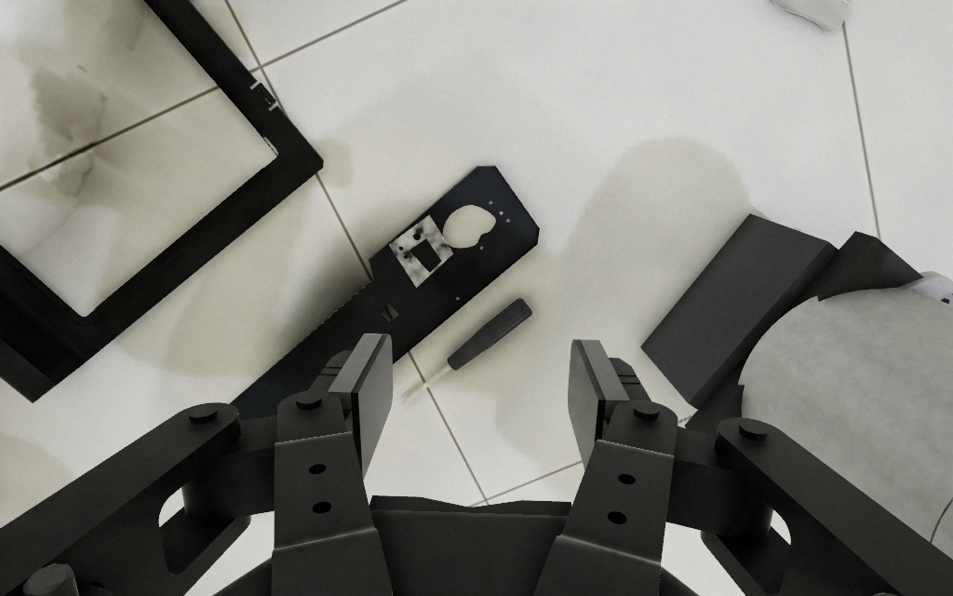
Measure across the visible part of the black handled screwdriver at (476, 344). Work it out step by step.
Actual span ≈ 13.6 cm
Endpoints: (402, 403), (528, 304)
Span in the image = sqrt((528 - 402)^2 + (403 - 304)^2) = 160 px
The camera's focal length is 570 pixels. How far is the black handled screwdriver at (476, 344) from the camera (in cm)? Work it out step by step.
Depth = focal length * actual span / span in the image = 570 * 13.6 / 160 = 48.5 cm
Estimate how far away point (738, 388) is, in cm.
38.0
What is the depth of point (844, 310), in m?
0.349
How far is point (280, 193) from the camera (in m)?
0.423
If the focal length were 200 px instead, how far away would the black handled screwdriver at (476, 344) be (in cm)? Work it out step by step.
Depth = focal length * actual span / span in the image = 200 * 13.6 / 160 = 17.0 cm
